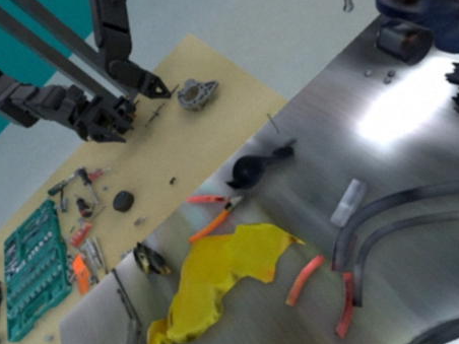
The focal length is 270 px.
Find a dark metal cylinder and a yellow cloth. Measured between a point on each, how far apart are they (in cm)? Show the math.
Dark metal cylinder: pixel (403, 42), depth ≈ 45.1 cm
Yellow cloth: pixel (201, 282), depth ≈ 47.3 cm
Offset across the image ≈ 53.8 cm
Depth offset = 47.3 - 45.1 = 2.2 cm
Distance = √(offset across the image² + depth offset²) = √(53.8² + 2.2²) = 53.8 cm
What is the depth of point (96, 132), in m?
0.61
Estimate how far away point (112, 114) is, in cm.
63.4
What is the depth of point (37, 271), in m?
0.80
